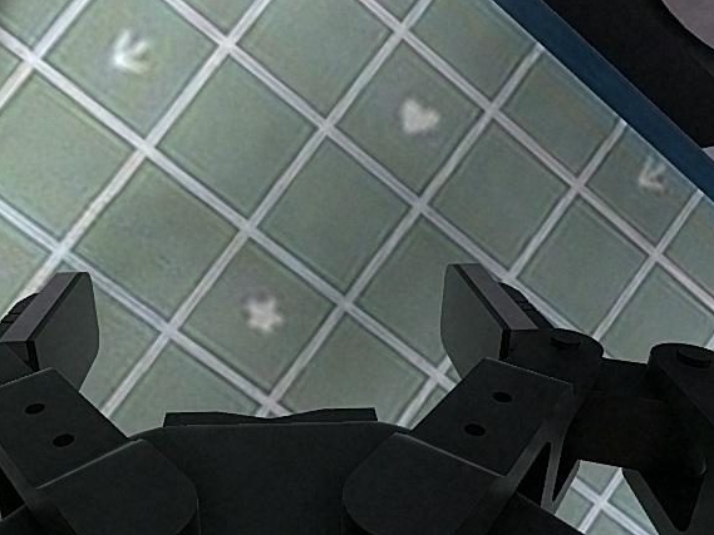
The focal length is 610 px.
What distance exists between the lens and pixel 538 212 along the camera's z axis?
26.7 centimetres

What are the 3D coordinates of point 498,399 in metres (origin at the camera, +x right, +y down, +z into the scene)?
(0.018, 0.018, 0.085)

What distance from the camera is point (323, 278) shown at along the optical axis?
24.0 centimetres

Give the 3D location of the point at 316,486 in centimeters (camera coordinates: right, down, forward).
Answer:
(-0.5, 2.7, 7.4)

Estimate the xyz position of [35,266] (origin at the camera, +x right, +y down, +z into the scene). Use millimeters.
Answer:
(-118, -1, 209)

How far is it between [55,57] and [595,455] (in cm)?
21.0

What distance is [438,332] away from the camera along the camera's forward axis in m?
0.26

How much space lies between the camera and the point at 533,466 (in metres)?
0.09

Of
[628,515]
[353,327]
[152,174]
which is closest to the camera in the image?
[152,174]

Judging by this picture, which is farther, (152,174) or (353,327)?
(353,327)

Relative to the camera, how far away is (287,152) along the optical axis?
235 millimetres

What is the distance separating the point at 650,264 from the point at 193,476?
0.26 metres

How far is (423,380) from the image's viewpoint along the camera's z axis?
25.3cm

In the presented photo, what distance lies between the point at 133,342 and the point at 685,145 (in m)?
0.25

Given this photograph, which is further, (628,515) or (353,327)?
(628,515)

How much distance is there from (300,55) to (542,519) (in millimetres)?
203

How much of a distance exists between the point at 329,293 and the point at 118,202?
8.8cm

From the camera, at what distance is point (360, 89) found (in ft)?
0.80

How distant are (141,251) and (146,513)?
0.580 feet

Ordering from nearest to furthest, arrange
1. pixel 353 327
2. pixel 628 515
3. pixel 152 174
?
pixel 152 174 → pixel 353 327 → pixel 628 515

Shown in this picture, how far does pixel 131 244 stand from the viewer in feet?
0.72

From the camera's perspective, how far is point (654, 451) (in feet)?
0.35
